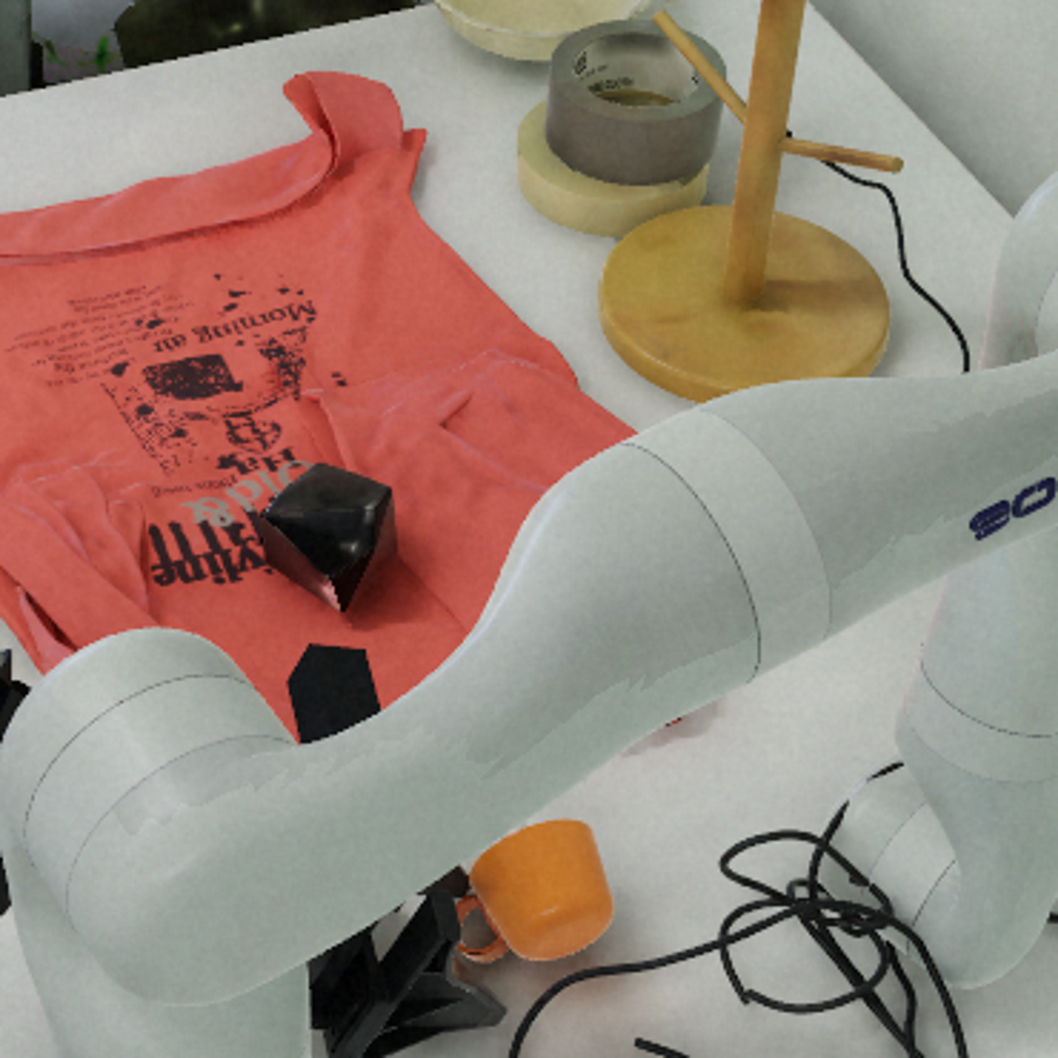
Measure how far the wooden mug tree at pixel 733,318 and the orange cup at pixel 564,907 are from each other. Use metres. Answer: Between the wooden mug tree at pixel 733,318 and the orange cup at pixel 564,907, the distance is 0.44 metres.
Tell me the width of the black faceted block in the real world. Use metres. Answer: From the image, the width of the black faceted block is estimated at 0.06 metres.
